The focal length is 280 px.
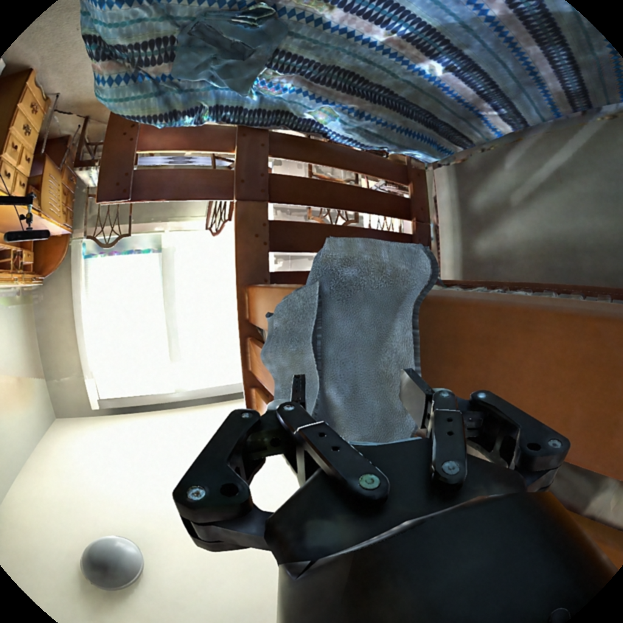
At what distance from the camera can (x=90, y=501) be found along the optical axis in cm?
102.2

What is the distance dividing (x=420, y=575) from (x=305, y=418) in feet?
0.275

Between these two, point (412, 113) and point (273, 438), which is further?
point (412, 113)

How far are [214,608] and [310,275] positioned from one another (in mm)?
1316

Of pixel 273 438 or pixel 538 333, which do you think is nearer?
pixel 273 438

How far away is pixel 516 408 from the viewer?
0.095 meters

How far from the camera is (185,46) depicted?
16.93 inches

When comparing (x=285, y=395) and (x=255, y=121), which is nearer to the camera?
(x=285, y=395)

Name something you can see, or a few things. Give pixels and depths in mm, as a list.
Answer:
- dark cloth (212, 38): 436 mm
- chair (232, 204): 1864 mm

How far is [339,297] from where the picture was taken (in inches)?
14.59

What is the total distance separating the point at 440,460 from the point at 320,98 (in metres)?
1.015

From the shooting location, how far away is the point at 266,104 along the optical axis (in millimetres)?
791

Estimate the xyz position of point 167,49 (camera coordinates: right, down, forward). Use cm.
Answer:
(-37.8, -68.8, 42.1)

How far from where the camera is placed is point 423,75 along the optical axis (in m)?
0.600

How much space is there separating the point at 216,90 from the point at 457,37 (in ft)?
2.494

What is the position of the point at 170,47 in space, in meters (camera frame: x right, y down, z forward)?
(-0.371, -0.692, 0.417)

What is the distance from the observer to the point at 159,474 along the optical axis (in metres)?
1.457

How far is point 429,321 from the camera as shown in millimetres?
292
